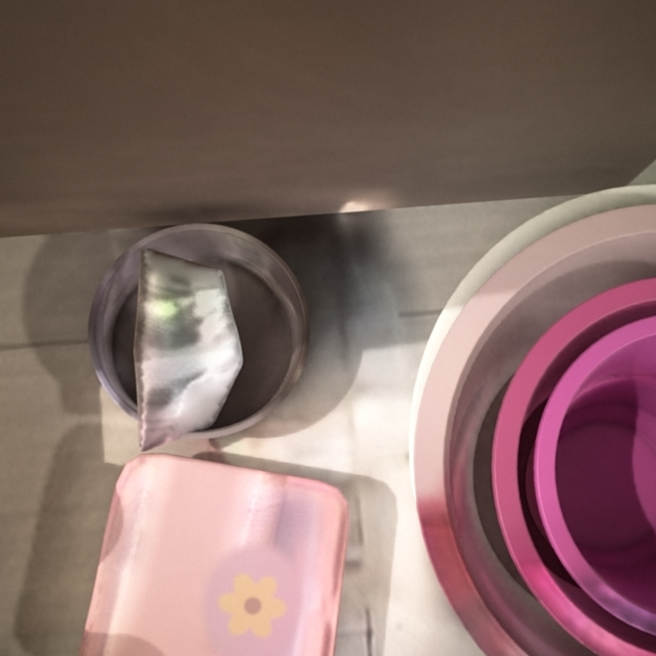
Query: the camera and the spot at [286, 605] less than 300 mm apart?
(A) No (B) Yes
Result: A
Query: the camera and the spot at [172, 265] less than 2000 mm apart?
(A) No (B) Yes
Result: B
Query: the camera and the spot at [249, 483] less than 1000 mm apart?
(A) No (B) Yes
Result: B
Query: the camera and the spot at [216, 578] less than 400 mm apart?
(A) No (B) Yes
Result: A
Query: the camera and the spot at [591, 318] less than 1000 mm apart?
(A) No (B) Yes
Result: B
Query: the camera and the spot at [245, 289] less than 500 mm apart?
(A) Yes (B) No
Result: B
